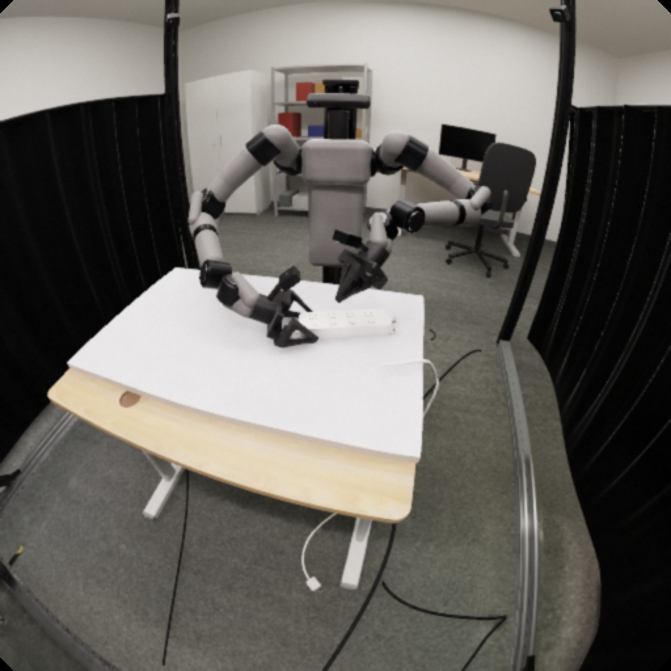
farther from viewpoint point (x=535, y=463) vs point (x=392, y=579): Point (x=535, y=463).
point (x=180, y=374) distance from the white power strip at (x=317, y=321): 31.0 cm.
true distance point (x=392, y=579) to point (x=535, y=463): 76.6 cm.
depth reading for the white power strip at (x=317, y=321): 69.0 cm.
point (x=401, y=634) depth value: 63.1 cm.
larger camera distance point (x=180, y=374) or point (x=106, y=258): Point (x=106, y=258).
